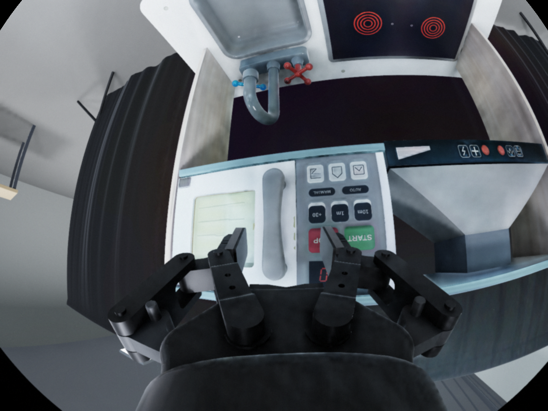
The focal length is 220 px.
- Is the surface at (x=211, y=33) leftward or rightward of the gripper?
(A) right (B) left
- (B) left
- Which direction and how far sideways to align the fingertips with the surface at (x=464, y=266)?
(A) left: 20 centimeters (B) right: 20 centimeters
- (B) right: 20 centimeters
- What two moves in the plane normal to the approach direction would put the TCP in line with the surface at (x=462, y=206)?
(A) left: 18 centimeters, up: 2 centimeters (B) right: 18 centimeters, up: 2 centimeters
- (B) right: 18 centimeters, up: 2 centimeters
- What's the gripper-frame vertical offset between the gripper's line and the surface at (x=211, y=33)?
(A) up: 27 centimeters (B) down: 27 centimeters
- (A) up: 27 centimeters
